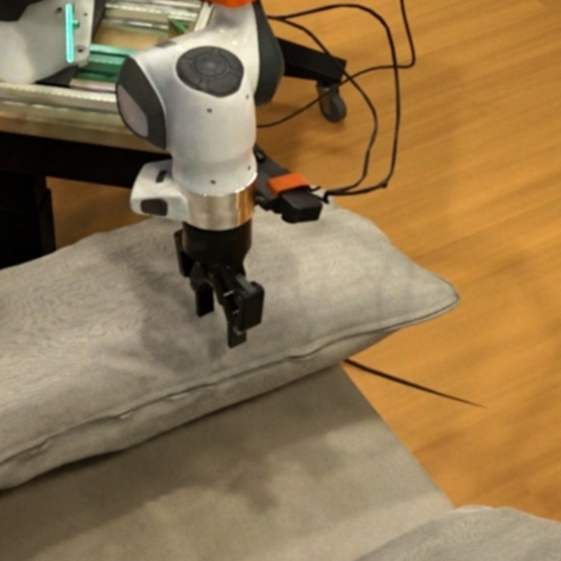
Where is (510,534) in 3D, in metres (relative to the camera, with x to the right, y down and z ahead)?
(0.239, 0.264, 1.718)

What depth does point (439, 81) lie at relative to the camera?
133.81 inches

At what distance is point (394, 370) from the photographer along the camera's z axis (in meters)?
2.793

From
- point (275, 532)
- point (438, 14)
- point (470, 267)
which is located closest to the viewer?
point (275, 532)

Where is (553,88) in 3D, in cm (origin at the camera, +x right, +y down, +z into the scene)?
(55.8, -39.2, 339.2)

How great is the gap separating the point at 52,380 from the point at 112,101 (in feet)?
1.333

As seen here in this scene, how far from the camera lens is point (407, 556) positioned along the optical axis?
1.700m

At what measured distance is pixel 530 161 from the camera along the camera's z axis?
3.216m

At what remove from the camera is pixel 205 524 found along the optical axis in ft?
6.480

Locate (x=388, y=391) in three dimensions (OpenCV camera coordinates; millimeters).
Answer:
(180, 186, 2758)

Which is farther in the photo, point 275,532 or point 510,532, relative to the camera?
point 275,532

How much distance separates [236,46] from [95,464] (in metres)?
0.595

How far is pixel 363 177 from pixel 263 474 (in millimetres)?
440

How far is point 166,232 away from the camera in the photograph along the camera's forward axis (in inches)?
79.44

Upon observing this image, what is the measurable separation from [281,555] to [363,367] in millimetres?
866

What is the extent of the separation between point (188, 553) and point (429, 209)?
4.281 feet

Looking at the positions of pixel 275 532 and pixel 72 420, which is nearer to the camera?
pixel 72 420

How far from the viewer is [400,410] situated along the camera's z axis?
272.7 centimetres

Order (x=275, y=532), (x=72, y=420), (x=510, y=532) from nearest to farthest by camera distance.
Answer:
(x=510, y=532) < (x=72, y=420) < (x=275, y=532)

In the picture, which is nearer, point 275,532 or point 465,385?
point 275,532

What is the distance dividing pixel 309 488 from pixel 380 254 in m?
0.307

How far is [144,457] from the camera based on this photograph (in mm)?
2049

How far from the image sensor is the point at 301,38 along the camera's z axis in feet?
11.471
